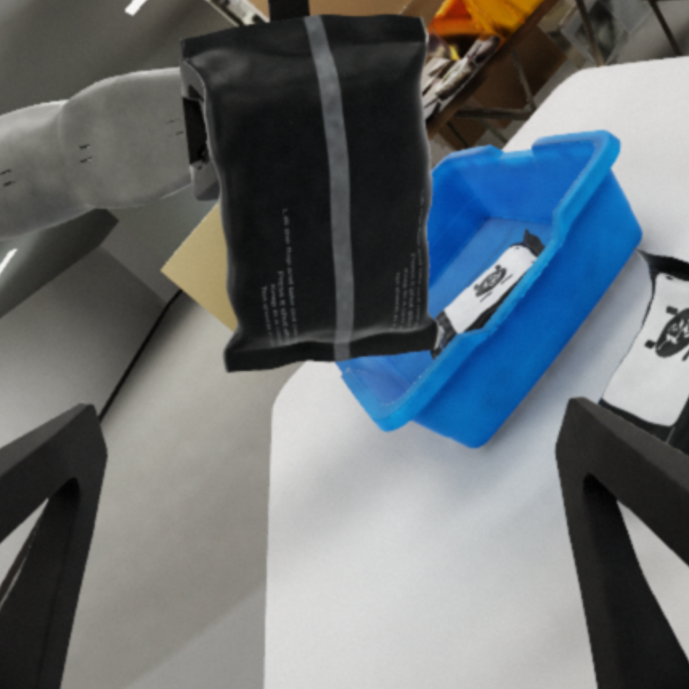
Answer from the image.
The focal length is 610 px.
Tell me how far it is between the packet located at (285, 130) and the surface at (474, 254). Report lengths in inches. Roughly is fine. 18 inches.
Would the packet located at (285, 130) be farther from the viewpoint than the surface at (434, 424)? No.
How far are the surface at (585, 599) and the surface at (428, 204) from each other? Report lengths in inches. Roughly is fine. 6 inches.
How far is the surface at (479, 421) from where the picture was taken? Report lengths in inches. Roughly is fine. 15 inches.
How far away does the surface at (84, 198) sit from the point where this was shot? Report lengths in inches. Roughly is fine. 16 inches.
